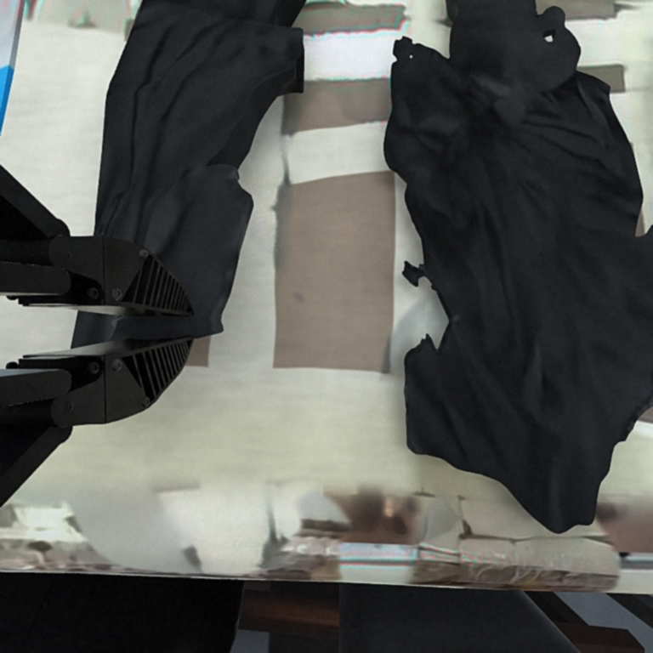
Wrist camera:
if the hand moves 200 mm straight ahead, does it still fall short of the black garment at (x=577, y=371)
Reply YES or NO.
NO
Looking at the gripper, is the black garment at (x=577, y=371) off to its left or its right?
right
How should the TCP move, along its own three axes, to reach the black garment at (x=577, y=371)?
right by 228 mm, down by 30 mm, forward by 86 mm
